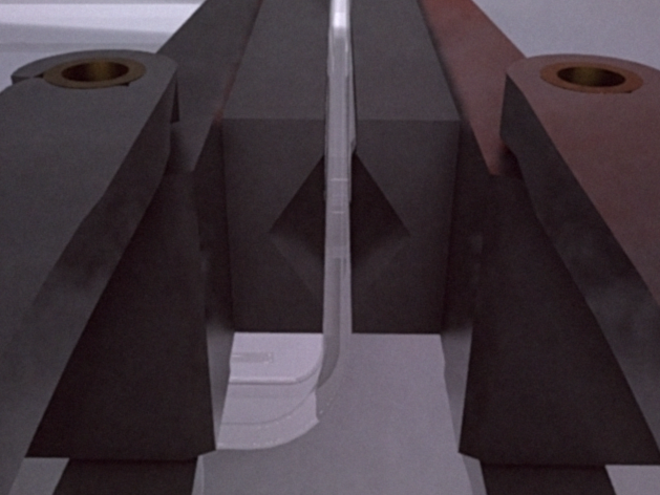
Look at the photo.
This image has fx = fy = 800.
(1) Guess how far the spot at pixel (x=164, y=47) is from the lens. [mm]
Solution: 71
(2) What distance separates the spot at pixel (x=377, y=235) from the camera in mm?
Solution: 70
(3) From where the camera is, is the spot at pixel (x=453, y=299) the more distant one compared to the spot at pixel (x=401, y=438)?
Solution: No.
(4) What's the depth to the spot at pixel (x=289, y=207) in mm?
Solution: 72
(5) What's the z-distance of the spot at pixel (x=230, y=168) from the camera in mm?
Solution: 60
(6) Could you estimate how far the spot at pixel (x=611, y=14) is from the camera in mm?
Solution: 185
